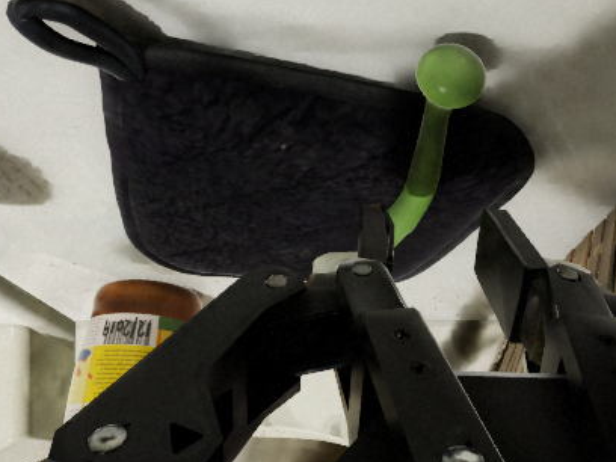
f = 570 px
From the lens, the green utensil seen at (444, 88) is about 0.15 m away.
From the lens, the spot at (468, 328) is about 0.42 m away.
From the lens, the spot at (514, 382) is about 0.10 m away.
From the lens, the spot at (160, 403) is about 0.09 m away.
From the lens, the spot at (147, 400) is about 0.09 m away.
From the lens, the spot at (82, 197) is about 0.26 m away.
